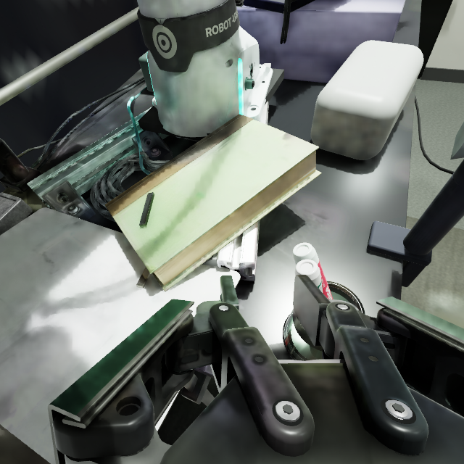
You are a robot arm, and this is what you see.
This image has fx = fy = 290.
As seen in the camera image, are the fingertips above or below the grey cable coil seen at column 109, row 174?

The fingertips appear below the grey cable coil seen at column 109, row 174 in the camera image.

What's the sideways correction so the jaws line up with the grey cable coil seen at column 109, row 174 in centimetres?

Something like 17.7 centimeters left.

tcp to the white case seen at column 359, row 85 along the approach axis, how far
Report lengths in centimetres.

Around 25.0 centimeters forward.

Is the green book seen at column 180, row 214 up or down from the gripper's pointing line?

It's up.

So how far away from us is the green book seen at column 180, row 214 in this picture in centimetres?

About 30.3 centimeters.

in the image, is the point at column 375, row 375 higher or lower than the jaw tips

The point at column 375, row 375 is lower in the image.

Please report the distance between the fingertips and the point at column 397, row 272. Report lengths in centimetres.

Around 22.9 centimeters to the point at column 397, row 272.

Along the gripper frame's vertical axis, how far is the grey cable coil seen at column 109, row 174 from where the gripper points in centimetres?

Around 5.3 centimeters up, I think.

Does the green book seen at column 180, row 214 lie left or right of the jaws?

left

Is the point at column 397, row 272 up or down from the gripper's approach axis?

Shift down.

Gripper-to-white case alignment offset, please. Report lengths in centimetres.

Jog 16.2 centimeters right and 16.6 centimeters up.

